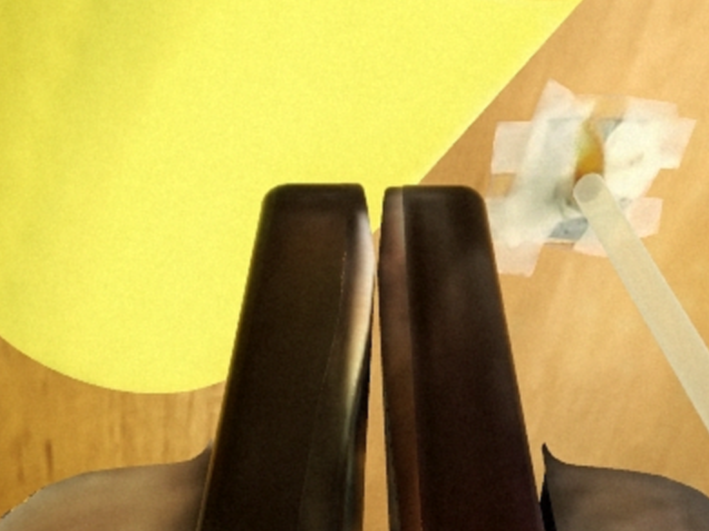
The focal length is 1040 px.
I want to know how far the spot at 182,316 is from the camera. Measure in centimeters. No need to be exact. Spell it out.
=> Fourteen centimetres
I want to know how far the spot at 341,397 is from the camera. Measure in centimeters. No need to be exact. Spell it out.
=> Six centimetres
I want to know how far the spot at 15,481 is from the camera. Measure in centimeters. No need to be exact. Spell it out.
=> Twenty-four centimetres
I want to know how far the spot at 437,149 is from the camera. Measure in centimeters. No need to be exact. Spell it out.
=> Thirteen centimetres
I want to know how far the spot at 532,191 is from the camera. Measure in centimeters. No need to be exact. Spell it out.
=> Twenty-two centimetres
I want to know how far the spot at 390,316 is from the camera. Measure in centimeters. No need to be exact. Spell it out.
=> Six centimetres
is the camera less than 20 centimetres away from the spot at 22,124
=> Yes
